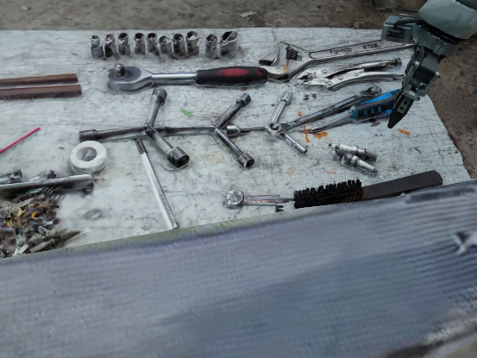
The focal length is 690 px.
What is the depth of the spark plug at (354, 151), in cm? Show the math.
True size ≈ 6.6 cm
Edges: (337, 143), (375, 160)
Size in the image = √((375 − 337)² + (160 − 143)²) = 42 px
Depth = focal length × true size ÷ size in the image = 690 × 6.6 ÷ 42 = 108.4 cm
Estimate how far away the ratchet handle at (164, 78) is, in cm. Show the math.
True size ≈ 27.5 cm
Edges: (106, 78), (268, 78)
Size in the image = 268 − 106 = 162 px
Depth = focal length × true size ÷ size in the image = 690 × 27.5 ÷ 162 = 117.1 cm
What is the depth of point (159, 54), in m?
1.23
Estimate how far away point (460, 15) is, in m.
0.91
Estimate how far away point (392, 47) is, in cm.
126.1
